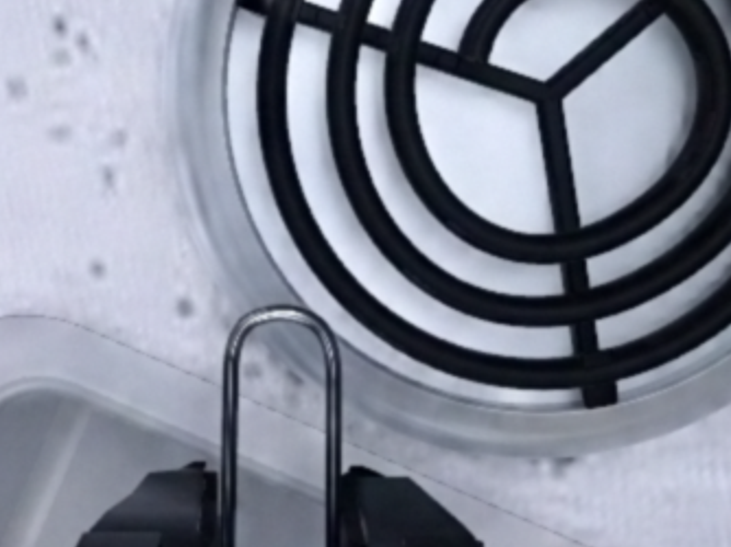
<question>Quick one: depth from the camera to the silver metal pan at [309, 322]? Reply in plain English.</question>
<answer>180 millimeters.</answer>
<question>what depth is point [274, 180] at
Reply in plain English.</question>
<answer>Depth: 209 millimeters.</answer>
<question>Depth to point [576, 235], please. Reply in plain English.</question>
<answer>Close to 216 millimeters.</answer>
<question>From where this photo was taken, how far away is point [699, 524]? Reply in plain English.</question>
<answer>244 millimeters from the camera.</answer>
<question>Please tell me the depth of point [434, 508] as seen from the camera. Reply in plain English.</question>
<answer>About 174 millimeters from the camera.</answer>
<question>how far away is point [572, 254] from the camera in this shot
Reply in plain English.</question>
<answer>It's roughly 215 millimeters from the lens.</answer>
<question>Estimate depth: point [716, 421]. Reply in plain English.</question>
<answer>Roughly 241 millimeters.</answer>
